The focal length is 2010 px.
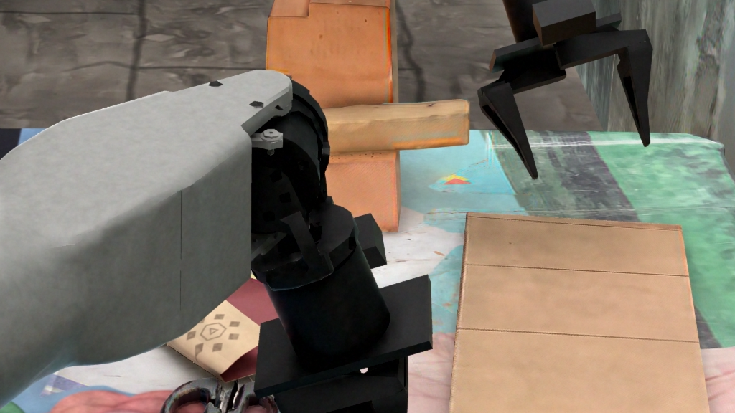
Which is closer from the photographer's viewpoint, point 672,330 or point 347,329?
point 347,329

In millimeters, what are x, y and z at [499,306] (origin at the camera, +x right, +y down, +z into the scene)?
(100, 76, 1522)

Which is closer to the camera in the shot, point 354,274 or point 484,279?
point 354,274

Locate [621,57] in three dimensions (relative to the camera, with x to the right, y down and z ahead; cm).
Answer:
(20.0, -11.8, 158.4)

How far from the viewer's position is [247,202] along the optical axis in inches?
39.72

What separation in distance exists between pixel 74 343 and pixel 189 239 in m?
0.077

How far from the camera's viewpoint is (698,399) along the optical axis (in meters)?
1.398

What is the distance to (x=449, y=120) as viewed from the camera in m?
1.666

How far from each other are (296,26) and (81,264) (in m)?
0.785

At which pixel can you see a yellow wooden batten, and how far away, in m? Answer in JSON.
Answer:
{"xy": [445, 127], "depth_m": 1.668}

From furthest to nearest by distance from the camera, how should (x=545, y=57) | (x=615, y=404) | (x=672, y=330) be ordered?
(x=545, y=57), (x=672, y=330), (x=615, y=404)

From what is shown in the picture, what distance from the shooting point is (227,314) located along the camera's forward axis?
1.454 m

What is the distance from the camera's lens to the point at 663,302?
1537 mm

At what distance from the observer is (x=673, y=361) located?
1448 millimetres

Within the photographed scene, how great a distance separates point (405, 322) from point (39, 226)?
25.7 cm

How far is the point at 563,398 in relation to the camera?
1394 mm

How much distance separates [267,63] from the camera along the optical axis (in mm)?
1701

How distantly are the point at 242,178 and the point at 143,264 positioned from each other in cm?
7.5
